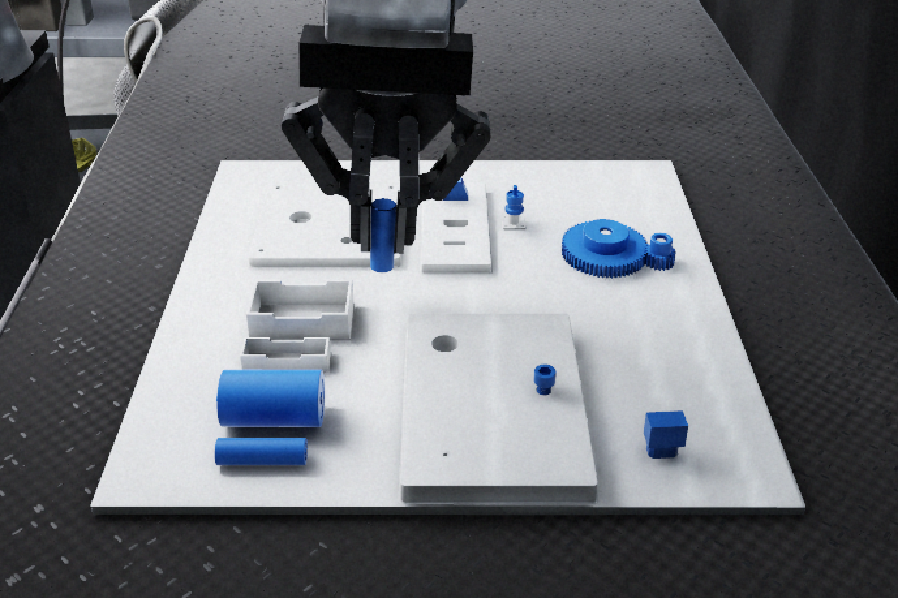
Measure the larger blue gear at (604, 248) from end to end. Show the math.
Actual span ≈ 5.9 cm
Endpoints: (561, 248), (643, 248)
Span in the image = 643 − 561 = 82 px
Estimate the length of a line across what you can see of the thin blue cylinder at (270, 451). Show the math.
Actual span ≈ 5.2 cm
Endpoints: (214, 451), (307, 451)
Span in the image = 307 − 214 = 93 px
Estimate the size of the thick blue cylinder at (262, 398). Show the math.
Actual span ≈ 6.1 cm
Endpoints: (216, 398), (324, 398)
Span in the image = 324 − 216 = 108 px
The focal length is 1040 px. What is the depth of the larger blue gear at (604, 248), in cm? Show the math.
Depth = focal length × actual span / span in the image = 1040 × 5.9 / 82 = 74.8 cm
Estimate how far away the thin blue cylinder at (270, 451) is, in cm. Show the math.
Depth = focal length × actual span / span in the image = 1040 × 5.2 / 93 = 58.2 cm
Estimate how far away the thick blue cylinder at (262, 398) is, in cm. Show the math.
Depth = focal length × actual span / span in the image = 1040 × 6.1 / 108 = 58.7 cm
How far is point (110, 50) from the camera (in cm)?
194.8
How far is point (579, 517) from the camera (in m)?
0.56
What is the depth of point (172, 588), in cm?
52.2
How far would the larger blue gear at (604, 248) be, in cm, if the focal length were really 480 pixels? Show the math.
Depth = focal length × actual span / span in the image = 480 × 5.9 / 82 = 34.5 cm
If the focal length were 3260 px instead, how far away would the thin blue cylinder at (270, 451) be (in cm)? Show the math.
Depth = focal length × actual span / span in the image = 3260 × 5.2 / 93 = 182.3 cm
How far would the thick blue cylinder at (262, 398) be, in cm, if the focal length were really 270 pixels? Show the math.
Depth = focal length × actual span / span in the image = 270 × 6.1 / 108 = 15.2 cm
